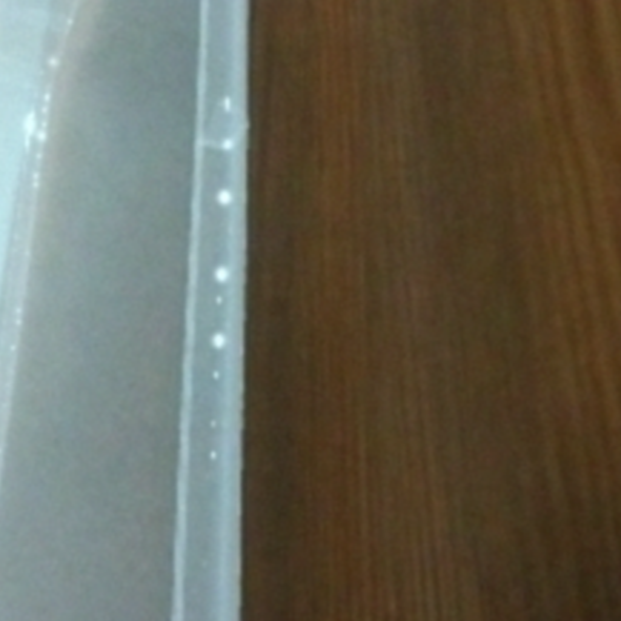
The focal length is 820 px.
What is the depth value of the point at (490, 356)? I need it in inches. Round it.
about 3 in
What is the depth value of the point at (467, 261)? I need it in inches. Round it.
about 3 in
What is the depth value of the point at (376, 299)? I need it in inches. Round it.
about 4 in
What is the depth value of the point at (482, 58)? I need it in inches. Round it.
about 4 in
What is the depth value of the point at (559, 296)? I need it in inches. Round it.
about 3 in
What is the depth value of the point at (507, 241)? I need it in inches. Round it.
about 3 in
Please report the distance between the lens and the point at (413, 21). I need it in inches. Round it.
about 4 in
